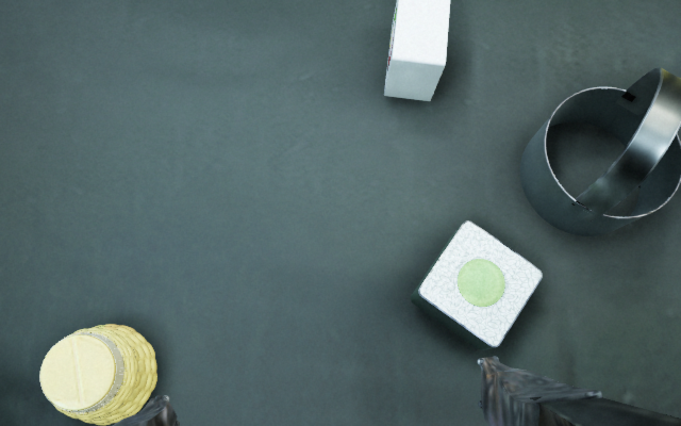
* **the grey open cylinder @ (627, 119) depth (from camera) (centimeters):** 27.9
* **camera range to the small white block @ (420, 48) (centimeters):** 26.1
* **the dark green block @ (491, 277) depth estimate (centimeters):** 25.4
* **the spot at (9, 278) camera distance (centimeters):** 26.9
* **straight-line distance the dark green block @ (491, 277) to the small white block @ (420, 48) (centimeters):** 9.6
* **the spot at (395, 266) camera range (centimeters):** 27.6
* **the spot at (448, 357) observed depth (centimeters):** 26.7
